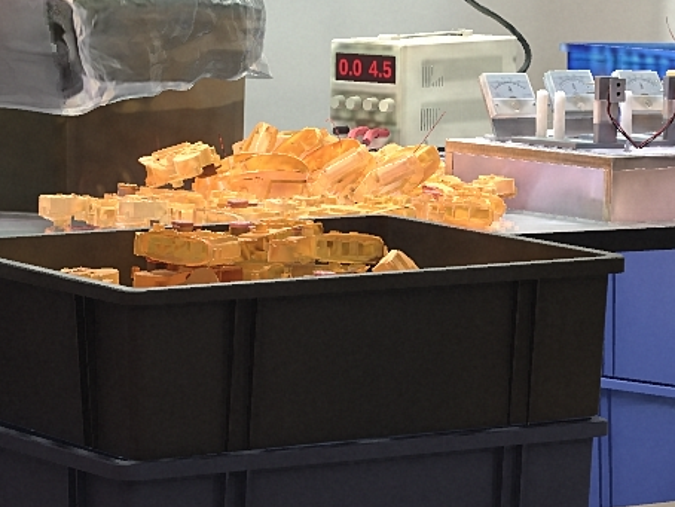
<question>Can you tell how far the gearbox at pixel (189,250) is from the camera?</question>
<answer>3.30 meters</answer>
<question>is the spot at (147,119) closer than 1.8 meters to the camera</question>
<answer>No</answer>
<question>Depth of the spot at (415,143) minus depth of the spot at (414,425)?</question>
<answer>1.61 meters</answer>
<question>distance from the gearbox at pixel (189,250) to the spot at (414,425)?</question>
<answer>0.34 meters</answer>
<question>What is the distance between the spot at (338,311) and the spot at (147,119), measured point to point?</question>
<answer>0.88 meters</answer>
